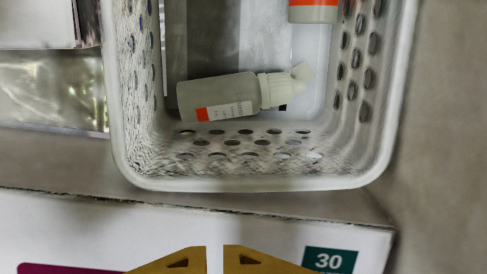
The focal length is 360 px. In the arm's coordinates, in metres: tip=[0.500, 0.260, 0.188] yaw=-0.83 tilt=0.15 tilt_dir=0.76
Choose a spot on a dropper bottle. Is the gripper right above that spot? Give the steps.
Dropper bottle: at (225, 93)
Going straight down, the gripper lands at: (215, 129)
Error right in the picture ~ 0.005 m
Error up in the picture ~ 0.024 m
Picture right, in the arm's axes = (cos(yaw), sin(yaw)) = (cos(-0.83), sin(-0.83)) = (0.675, -0.738)
Picture up, in the arm's axes = (-sin(yaw), cos(yaw)) = (0.738, 0.675)
Move = error right * picture right + error up * picture up = 0.005 * (0.675, -0.738) + 0.024 * (0.738, 0.675) = (0.021, 0.013) m
Goal = tip + move = (0.500, 0.260) + (0.021, 0.013) = (0.521, 0.273) m
Length of the move = sqrt(0.021**2 + 0.013**2) = 0.025 m
Lined up (within 0.02 m)? 0.025 >= 0.02, so no
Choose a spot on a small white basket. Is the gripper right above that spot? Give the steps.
Small white basket: at (134, 147)
Going straight down, the gripper lands at: (215, 129)
Error right in the picture ~ -0.039 m
Error up in the picture ~ 0.003 m
Picture right, in the arm's axes = (cos(yaw), sin(yaw)) = (cos(-0.83), sin(-0.83)) = (0.675, -0.738)
Picture up, in the arm's axes = (-sin(yaw), cos(yaw)) = (0.738, 0.675)
Move = error right * picture right + error up * picture up = -0.039 * (0.675, -0.738) + 0.003 * (0.738, 0.675) = (-0.024, 0.031) m
Goal = tip + move = (0.500, 0.260) + (-0.024, 0.031) = (0.476, 0.291) m
Length of the move = sqrt((-0.024)**2 + 0.031**2) = 0.039 m
Lined up (within 0.02 m)? 0.039 >= 0.02, so no
